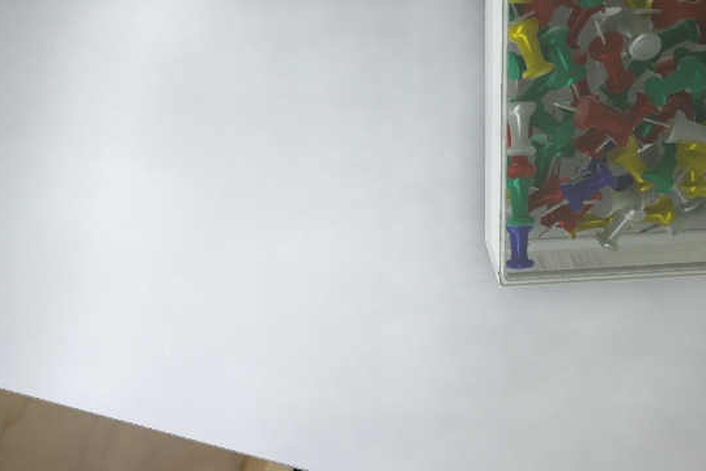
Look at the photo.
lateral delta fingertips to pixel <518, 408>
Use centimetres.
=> right: 5.1
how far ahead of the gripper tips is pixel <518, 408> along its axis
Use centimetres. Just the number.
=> 12.4
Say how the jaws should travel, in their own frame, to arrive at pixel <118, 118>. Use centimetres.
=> left: 6.0 / down: 1.0 / forward: 12.6
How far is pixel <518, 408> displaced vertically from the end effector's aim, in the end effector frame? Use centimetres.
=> down: 10.3
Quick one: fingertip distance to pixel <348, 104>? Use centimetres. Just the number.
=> 12.7
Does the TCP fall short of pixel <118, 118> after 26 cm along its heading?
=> no
